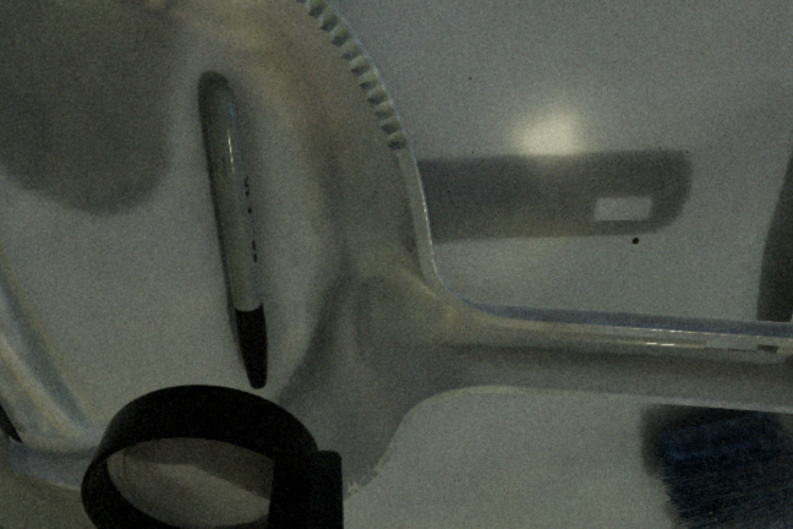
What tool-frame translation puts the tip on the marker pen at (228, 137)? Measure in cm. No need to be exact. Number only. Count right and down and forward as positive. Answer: (-3, -5, 9)
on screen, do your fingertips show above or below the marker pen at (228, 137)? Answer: below
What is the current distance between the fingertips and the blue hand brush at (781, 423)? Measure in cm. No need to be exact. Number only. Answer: 25
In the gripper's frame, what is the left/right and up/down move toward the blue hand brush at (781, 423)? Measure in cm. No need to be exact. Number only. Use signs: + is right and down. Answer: (21, 8)
